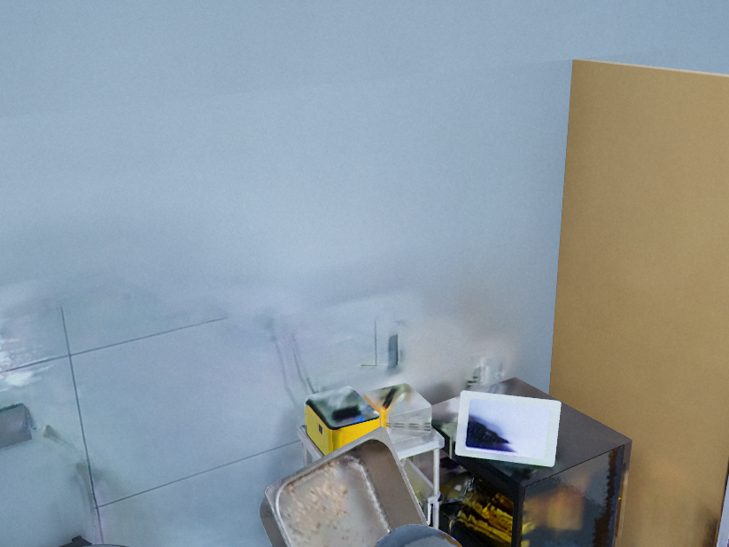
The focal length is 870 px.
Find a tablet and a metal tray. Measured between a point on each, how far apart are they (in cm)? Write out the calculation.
Tablet: pixel (507, 418), depth ≈ 222.6 cm
Metal tray: pixel (329, 519), depth ≈ 173.3 cm
Gap across the image ≈ 45.6 cm
Depth gap = 222.6 - 173.3 = 49.3 cm
Total distance = √(gap across the image² + depth gap²) = √(45.6² + 49.3²) = 67.2 cm
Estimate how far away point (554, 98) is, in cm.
247.2
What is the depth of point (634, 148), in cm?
234.7
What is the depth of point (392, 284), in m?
2.37
